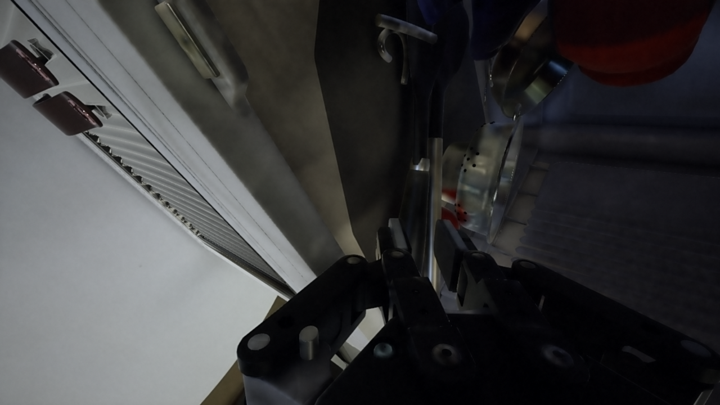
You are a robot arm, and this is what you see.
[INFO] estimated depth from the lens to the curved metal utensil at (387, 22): 15 cm
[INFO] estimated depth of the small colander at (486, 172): 21 cm
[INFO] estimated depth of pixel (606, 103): 27 cm
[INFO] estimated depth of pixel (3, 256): 27 cm
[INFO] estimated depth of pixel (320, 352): 9 cm
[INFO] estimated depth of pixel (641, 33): 9 cm
